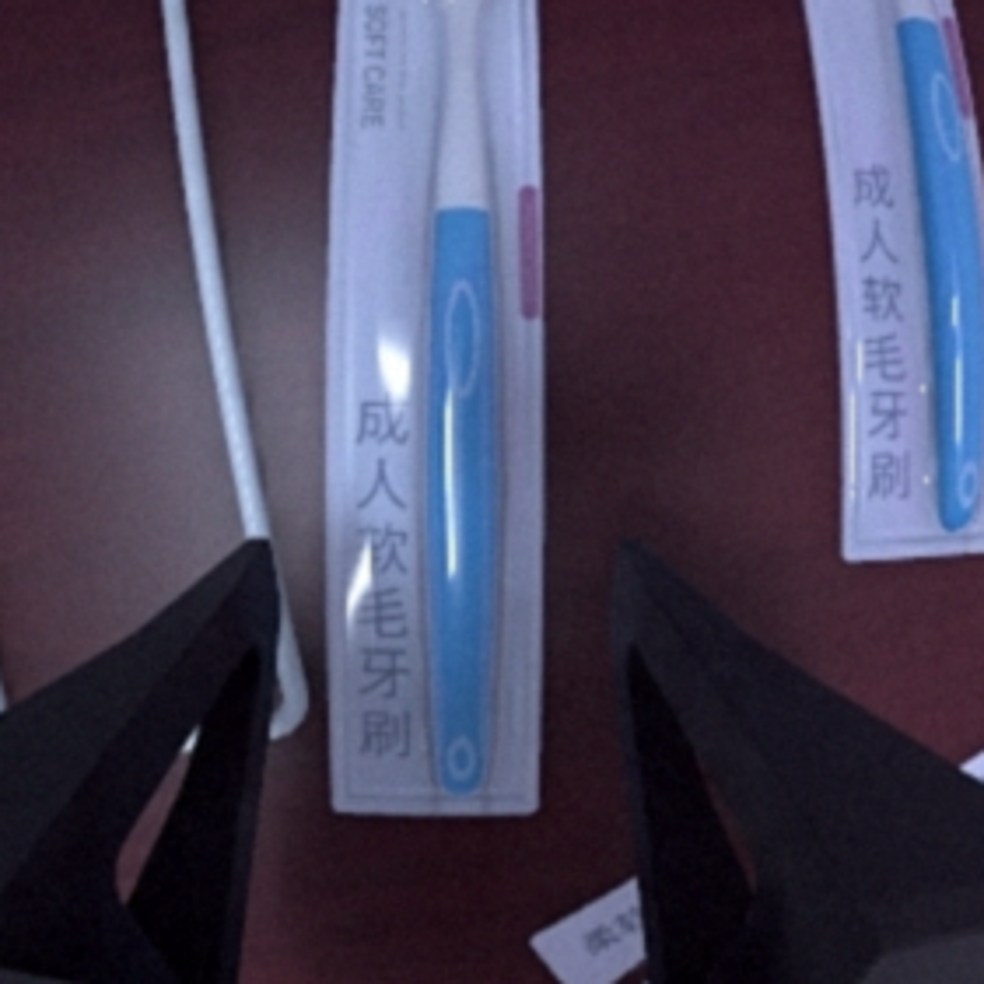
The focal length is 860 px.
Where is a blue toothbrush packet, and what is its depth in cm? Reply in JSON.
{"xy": [432, 22], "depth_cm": 15.7}
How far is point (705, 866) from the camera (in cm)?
9.3
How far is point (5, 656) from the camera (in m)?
0.16
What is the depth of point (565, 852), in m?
0.16
